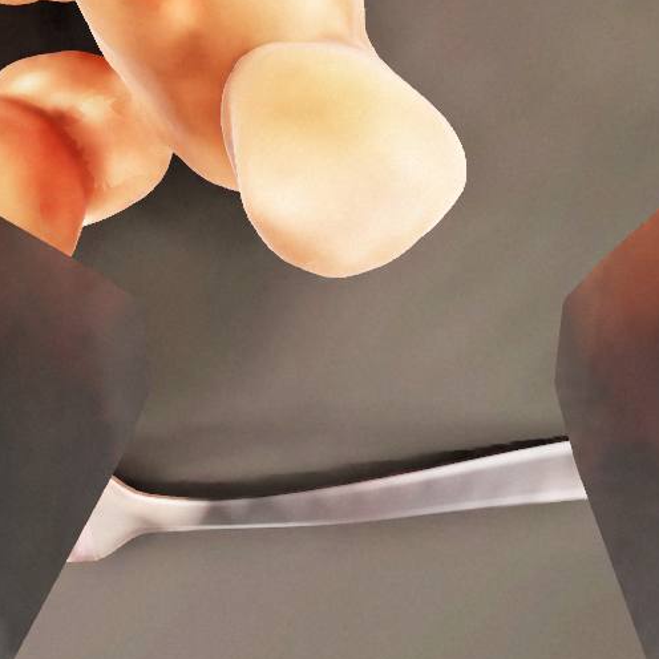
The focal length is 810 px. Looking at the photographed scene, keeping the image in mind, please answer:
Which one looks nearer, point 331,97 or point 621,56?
point 331,97

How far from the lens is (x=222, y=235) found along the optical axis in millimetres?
159

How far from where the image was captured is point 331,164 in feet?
0.281

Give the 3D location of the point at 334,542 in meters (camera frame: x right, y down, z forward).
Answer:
(0.001, 0.045, 0.175)

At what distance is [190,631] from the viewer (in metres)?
0.184

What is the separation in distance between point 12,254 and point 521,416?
0.396 feet

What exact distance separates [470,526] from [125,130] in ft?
0.340

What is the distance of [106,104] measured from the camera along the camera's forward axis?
0.130 m

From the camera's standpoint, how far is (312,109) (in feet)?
0.283

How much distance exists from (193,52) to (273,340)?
69 mm

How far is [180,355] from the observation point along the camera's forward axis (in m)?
0.167

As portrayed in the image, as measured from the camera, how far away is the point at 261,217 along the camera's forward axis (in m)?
0.091

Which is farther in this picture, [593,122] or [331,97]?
[593,122]

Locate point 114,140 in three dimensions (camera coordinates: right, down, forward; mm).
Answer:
(-34, -30, 129)

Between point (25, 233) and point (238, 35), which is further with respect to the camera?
point (238, 35)

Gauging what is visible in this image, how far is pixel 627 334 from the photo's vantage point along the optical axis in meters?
0.063

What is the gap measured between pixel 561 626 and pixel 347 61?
13.5 centimetres
